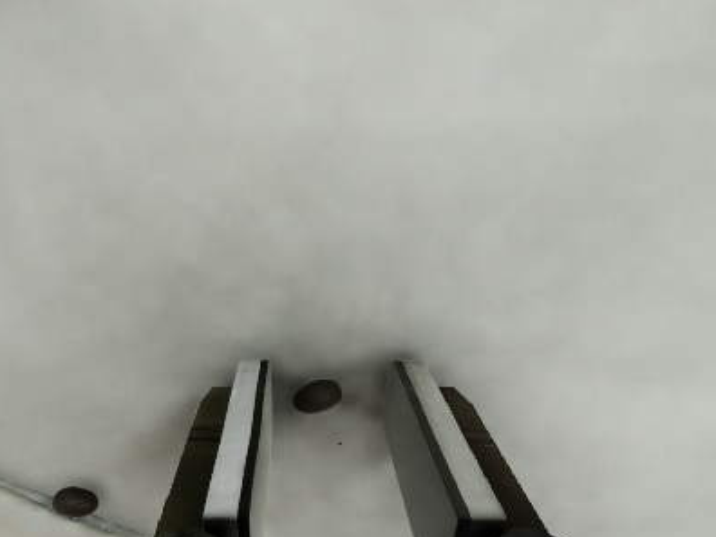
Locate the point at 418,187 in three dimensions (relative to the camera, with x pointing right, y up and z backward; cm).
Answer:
(1.0, 1.5, -7.2)

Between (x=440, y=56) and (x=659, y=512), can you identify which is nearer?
(x=440, y=56)

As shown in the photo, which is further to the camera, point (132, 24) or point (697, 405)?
point (697, 405)

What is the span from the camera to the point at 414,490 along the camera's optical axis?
0.07 m

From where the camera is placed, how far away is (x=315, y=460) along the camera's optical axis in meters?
0.10

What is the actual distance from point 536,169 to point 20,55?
9.0 centimetres

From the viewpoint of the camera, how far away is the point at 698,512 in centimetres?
12.3

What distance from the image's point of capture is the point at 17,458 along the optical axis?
0.08 m

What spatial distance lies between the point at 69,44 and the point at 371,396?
3.53 inches

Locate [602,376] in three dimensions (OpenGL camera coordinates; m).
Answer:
(0.054, -0.025, -0.097)

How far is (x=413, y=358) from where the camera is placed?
8.8cm

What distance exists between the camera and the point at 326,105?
0.06 metres

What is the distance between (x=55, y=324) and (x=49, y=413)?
0.03 metres

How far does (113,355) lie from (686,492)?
15.3 centimetres

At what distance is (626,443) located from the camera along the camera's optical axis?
0.11 meters

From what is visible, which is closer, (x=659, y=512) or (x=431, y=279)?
(x=431, y=279)

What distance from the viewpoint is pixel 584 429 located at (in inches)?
4.08

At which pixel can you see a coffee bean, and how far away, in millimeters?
[326, 393], 82 millimeters
